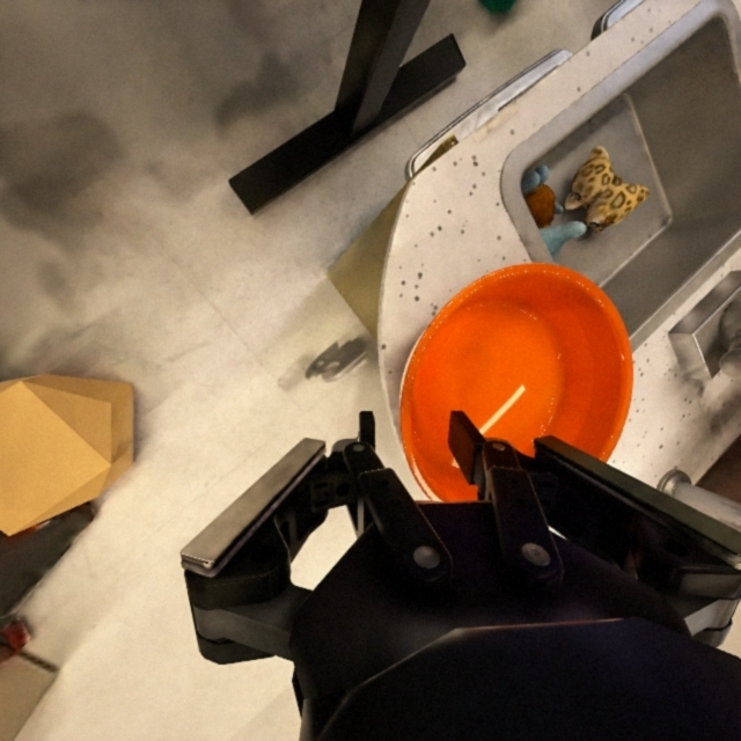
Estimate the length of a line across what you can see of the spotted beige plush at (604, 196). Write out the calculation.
Actual span ≈ 6.0 cm
Endpoints: (576, 170), (626, 216)
Span in the image = √((626 − 576)² + (216 − 170)²) = 68 px
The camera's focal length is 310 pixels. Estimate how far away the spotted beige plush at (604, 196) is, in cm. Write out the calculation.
Depth = focal length × actual span / span in the image = 310 × 6.0 / 68 = 27.4 cm
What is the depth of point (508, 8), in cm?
75.4
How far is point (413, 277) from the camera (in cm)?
19.9
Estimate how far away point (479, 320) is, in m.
0.214
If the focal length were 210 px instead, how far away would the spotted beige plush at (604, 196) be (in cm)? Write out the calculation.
Depth = focal length × actual span / span in the image = 210 × 6.0 / 68 = 18.5 cm
